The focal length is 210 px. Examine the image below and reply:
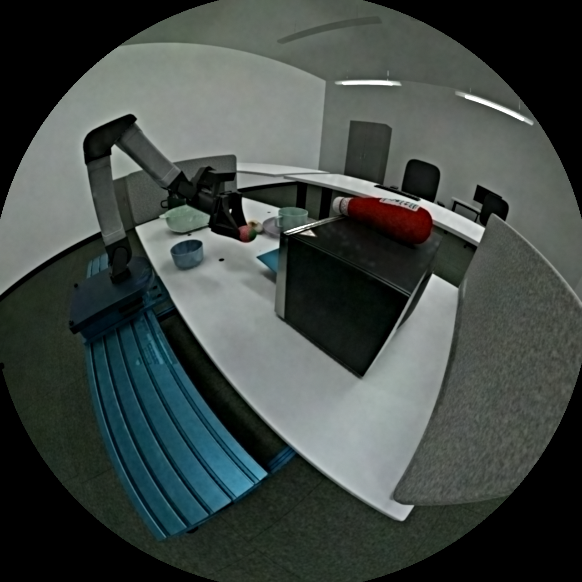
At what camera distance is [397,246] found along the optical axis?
328mm

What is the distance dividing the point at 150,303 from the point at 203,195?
0.32m

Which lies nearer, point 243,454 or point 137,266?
point 243,454

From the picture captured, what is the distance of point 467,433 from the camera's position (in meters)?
0.14

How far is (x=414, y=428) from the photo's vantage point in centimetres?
26.2

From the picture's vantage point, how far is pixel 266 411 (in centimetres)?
29.6

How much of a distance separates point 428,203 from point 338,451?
1618 millimetres

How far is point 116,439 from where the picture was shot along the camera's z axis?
0.20 m

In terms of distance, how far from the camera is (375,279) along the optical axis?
24.5 cm

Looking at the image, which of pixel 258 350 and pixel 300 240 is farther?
pixel 258 350

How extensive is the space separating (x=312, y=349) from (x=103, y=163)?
58.8 centimetres

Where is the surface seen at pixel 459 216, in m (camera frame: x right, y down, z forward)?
(1.278, -0.567, 1.127)

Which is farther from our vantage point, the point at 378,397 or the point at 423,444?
the point at 378,397

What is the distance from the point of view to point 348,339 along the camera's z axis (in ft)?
1.07

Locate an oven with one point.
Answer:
(317, 262)

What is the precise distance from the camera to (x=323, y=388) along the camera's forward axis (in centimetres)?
33.5

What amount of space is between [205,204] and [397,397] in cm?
61.5

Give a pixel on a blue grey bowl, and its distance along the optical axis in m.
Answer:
(190,258), 0.579 m

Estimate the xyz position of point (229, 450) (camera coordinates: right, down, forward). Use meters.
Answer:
(-0.096, 0.249, 0.245)

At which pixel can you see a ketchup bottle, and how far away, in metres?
(410, 222), 0.299 metres
